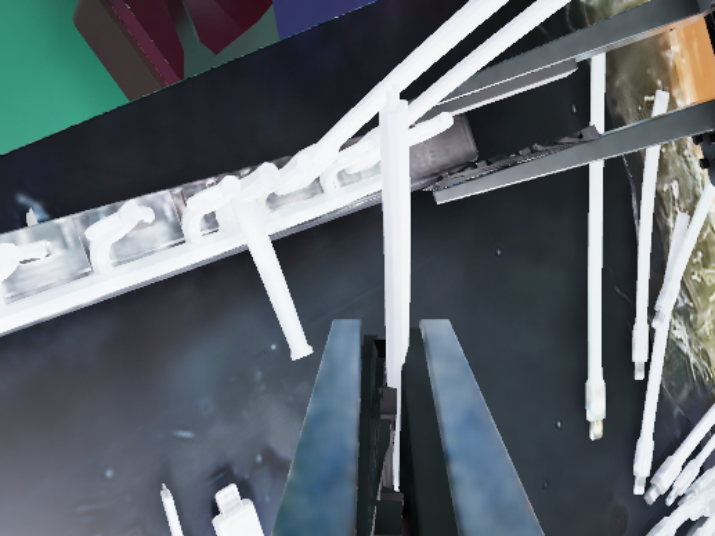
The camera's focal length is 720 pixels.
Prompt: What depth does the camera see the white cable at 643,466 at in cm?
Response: roughly 30.0 centimeters

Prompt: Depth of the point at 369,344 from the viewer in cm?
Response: roughly 9.0 centimeters

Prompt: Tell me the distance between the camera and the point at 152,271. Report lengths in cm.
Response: roughly 15.9 centimeters

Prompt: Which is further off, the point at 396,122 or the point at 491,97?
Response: the point at 491,97

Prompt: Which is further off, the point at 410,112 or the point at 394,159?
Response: the point at 410,112

